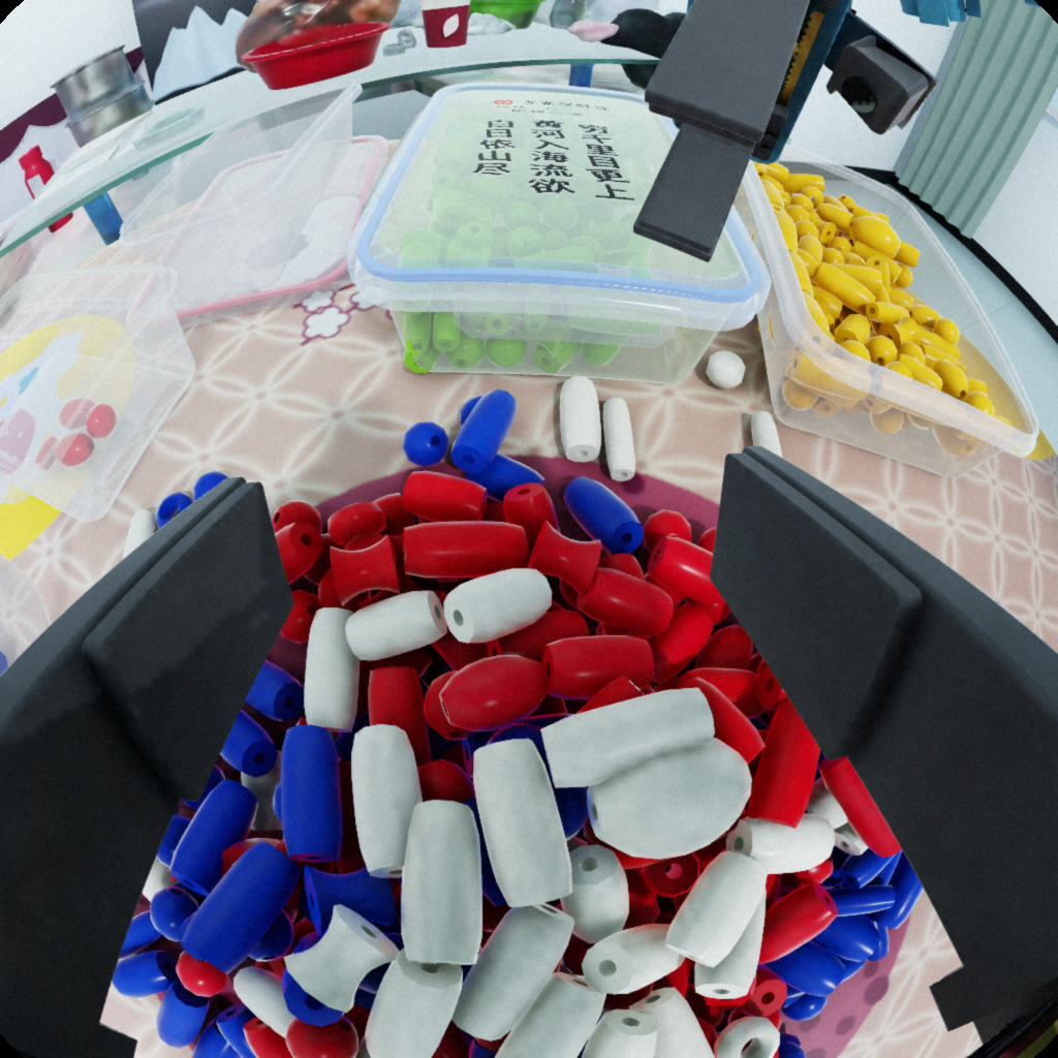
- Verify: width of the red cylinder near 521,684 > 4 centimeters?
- no
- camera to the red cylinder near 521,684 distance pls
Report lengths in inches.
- 4.0 inches
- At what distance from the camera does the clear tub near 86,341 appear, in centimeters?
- 19.9 centimeters
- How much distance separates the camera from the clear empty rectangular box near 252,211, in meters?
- 0.156 meters
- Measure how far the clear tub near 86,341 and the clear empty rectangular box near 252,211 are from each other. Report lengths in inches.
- 6.0 inches
